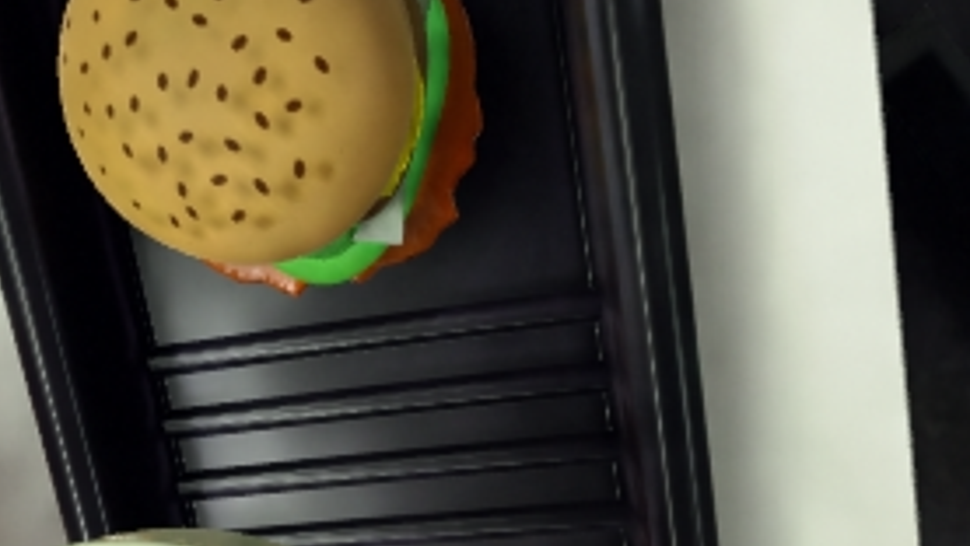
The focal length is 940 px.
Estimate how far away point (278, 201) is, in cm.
15.8
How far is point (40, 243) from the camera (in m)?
0.214
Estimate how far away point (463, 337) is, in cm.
22.4
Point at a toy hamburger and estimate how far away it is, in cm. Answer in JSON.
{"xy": [278, 124], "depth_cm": 15.2}
